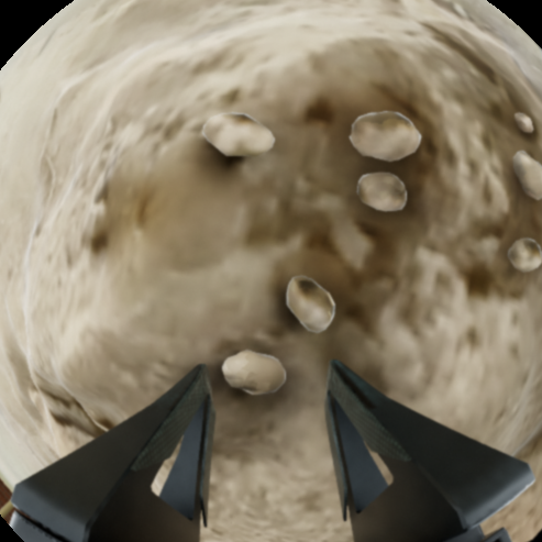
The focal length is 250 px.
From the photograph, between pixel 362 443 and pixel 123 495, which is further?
pixel 362 443

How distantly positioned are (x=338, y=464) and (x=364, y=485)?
0.013 meters

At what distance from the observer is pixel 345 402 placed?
0.214 ft

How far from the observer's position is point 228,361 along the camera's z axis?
9.0cm

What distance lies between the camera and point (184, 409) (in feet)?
0.191

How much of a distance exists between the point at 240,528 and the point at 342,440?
4.13 inches

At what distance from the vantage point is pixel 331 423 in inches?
2.96

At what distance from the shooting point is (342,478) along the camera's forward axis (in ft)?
0.193

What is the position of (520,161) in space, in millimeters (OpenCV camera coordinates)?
(109, -53, 61)

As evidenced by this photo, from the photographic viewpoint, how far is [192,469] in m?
0.061

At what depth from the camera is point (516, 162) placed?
0.209 ft

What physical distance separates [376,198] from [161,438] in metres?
0.098

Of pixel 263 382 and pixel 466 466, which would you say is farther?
pixel 263 382

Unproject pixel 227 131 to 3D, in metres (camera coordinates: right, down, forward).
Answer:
(-0.015, -0.048, 0.075)

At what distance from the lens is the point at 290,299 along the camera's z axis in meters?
0.091

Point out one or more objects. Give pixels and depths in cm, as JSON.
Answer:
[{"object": "small clod", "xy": [250, 376], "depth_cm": 8.4}]

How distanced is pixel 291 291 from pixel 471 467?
78 mm
